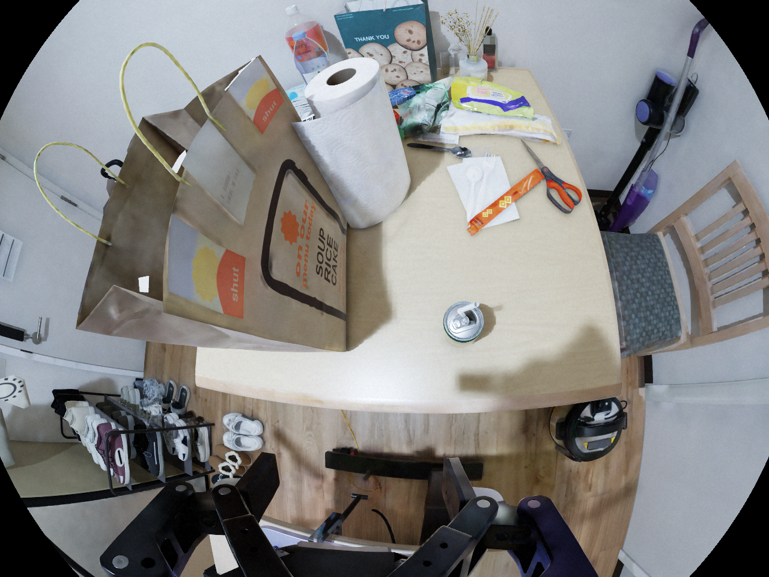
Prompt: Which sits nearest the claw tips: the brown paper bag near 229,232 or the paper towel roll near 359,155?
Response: Looks like the brown paper bag.

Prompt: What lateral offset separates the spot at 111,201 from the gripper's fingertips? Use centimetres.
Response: It comes to 30.0 cm to the left.

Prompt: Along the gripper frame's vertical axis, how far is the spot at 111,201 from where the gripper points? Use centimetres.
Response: For the arm to point straight at the spot at 111,201, its up/down shift in the end effector's frame is 19.8 cm up.

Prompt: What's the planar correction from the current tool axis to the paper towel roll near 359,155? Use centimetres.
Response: The in-plane displacement from the gripper axis to the paper towel roll near 359,155 amounts to 2.3 cm to the left and 29.4 cm up.

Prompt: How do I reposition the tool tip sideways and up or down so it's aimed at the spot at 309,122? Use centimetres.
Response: About 8.0 cm to the left and 30.7 cm up.

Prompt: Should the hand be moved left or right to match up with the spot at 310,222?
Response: I'm going with left.

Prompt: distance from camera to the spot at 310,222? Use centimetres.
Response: I'd estimate 39.0 cm.

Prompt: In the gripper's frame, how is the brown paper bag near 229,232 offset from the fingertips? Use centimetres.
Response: In the end effector's own frame, reaching the brown paper bag near 229,232 takes a move of 12.8 cm to the left, 14.9 cm up and 9.0 cm forward.

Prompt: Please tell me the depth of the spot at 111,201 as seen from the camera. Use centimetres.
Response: 21.5 cm.

